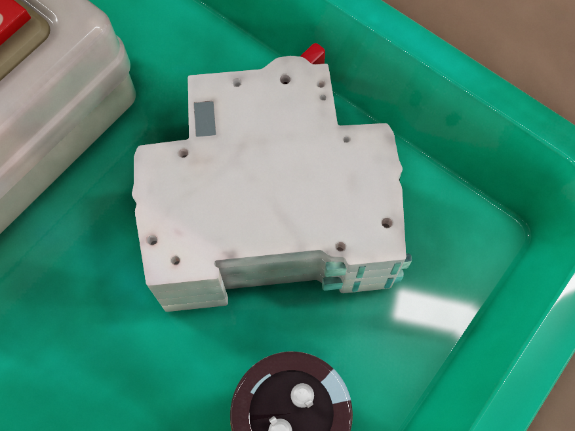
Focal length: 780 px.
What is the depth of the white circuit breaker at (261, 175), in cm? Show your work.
Physical span ~ 7.9 cm
Opposite edges: (132, 189), (399, 161)
Span in pixels = sqrt((399 - 132)**2 + (189 - 161)**2) = 268 px
Distance from the camera = focal length * physical span / span in pixels = 780 * 7.9 / 268 = 23.0 cm
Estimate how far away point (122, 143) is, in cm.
27.0
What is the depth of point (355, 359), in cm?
24.5
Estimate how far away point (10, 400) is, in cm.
23.8
